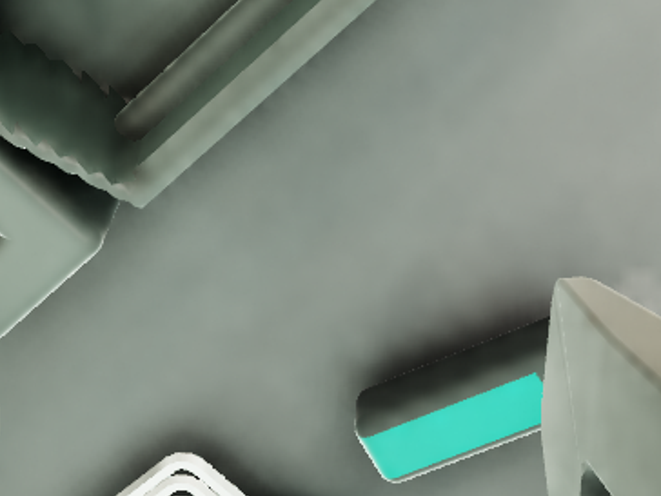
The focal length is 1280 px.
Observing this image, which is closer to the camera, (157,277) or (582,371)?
(582,371)

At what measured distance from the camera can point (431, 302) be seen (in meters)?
0.204

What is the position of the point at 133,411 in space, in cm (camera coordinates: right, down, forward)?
(-3.3, 2.7, 21.7)

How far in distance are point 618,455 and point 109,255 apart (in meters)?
0.138

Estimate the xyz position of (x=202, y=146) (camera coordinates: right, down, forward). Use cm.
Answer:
(-1.6, -1.3, 15.9)

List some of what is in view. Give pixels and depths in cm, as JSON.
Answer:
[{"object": "black green bar", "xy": [391, 415], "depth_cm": 20.1}]

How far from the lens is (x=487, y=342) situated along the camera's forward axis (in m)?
0.203

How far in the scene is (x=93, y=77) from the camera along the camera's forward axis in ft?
0.571

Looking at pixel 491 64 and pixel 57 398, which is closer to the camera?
pixel 491 64

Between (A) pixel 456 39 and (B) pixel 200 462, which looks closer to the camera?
(A) pixel 456 39

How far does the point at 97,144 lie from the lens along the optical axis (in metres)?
0.165

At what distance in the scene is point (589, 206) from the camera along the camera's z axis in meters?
0.194

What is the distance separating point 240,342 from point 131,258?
2.3cm

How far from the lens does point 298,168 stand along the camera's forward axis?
0.635ft

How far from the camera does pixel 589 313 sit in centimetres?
8.2

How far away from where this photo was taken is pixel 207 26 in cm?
17.0

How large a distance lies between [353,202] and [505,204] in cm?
2.3

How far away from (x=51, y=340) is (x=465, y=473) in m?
0.073
